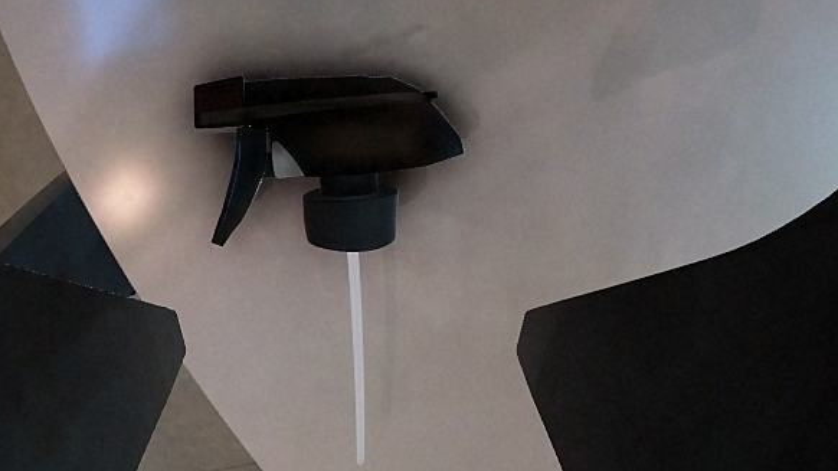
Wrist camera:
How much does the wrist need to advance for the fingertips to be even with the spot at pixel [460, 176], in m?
0.089 metres
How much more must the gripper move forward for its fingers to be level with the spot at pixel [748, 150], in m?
0.093 metres
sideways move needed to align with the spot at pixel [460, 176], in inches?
1.6 inches to the right
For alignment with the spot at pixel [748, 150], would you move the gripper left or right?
Right
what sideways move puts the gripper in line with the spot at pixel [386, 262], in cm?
1.3 centimetres to the right
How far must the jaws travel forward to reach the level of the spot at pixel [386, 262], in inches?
3.5 inches
